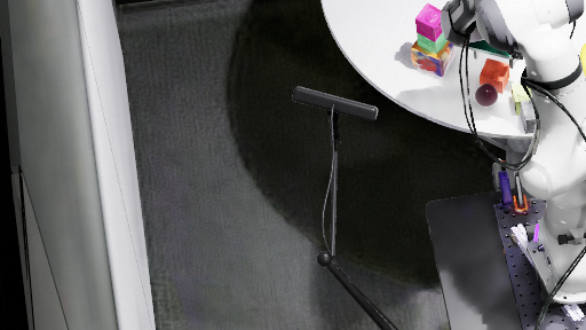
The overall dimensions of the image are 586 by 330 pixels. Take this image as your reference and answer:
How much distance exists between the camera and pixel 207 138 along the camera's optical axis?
236.25 inches

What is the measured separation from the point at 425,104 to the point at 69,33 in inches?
51.69

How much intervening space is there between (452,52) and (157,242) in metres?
1.097

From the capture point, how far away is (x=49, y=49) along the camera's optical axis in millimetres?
3486

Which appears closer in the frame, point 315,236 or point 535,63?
point 535,63

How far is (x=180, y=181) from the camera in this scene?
5.924m

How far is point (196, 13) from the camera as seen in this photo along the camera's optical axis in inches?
246.06

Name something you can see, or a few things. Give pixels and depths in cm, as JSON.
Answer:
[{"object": "magenta block", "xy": [433, 32], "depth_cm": 502.2}, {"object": "multicolored cube", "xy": [422, 56], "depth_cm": 511.2}, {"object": "dark red toy plum", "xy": [488, 96], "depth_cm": 506.3}]

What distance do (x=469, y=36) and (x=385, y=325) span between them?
0.697 metres

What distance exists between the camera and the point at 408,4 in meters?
5.288

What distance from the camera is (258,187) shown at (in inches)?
232.27

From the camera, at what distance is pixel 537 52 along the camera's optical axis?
432.7 cm

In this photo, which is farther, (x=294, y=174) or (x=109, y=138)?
(x=294, y=174)

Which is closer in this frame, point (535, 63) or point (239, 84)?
point (535, 63)

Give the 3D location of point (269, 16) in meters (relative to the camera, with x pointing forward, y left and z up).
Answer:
(6.229, 0.066, 0.418)

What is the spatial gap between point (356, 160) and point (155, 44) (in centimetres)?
69.8

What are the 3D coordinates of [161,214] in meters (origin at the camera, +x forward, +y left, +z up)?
(5.866, 0.348, -0.132)

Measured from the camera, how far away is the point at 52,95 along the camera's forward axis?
11.128ft
